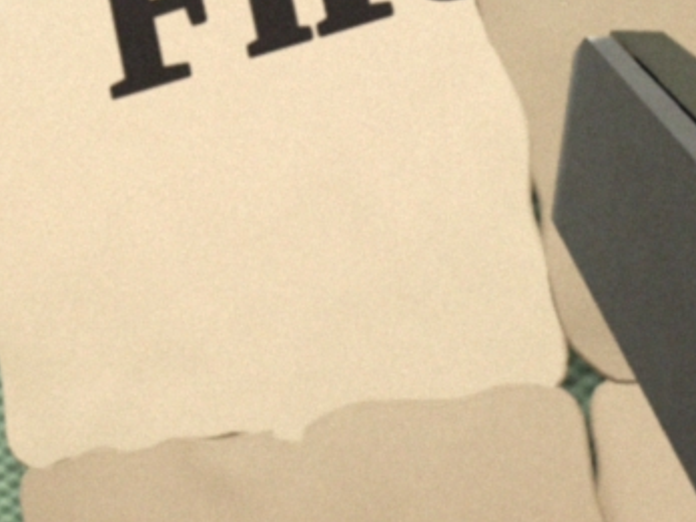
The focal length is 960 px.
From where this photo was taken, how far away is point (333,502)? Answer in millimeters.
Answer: 325
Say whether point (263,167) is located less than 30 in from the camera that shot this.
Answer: yes
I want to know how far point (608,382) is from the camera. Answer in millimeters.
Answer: 301
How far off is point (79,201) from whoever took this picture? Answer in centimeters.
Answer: 34.5
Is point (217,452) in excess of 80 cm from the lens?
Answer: no
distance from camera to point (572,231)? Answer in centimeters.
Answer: 7.8
